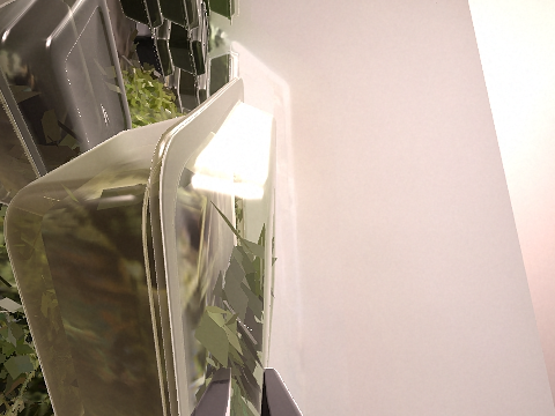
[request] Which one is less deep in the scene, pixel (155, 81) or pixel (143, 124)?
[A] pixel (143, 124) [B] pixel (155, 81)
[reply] [A]
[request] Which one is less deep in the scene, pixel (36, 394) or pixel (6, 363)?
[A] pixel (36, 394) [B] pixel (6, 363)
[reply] [B]
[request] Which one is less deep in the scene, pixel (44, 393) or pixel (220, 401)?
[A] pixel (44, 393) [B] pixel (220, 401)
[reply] [B]
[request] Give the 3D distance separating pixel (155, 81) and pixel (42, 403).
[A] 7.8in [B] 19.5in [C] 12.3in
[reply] [B]
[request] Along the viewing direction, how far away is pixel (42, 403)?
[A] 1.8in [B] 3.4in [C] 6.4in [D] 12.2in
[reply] [D]
